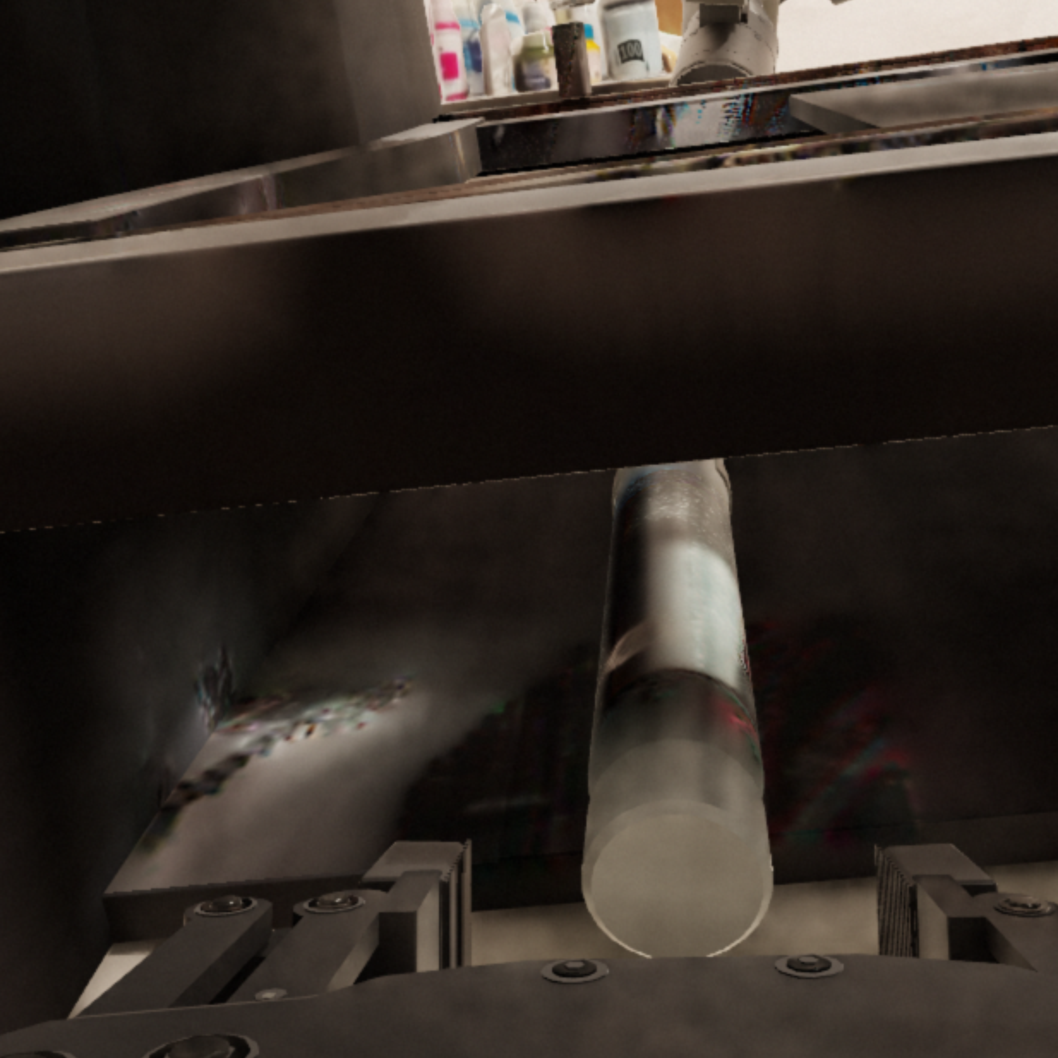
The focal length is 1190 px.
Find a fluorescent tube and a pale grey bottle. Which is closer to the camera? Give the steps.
Fluorescent tube: pixel (686, 787), depth ≈ 15.1 cm
Pale grey bottle: pixel (635, 45), depth ≈ 106.2 cm
Compare the depths: 15.1 < 106.2
Closer to the camera: fluorescent tube
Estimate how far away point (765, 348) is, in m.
0.12
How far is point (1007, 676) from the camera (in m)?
0.23
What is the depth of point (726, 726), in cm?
16.8
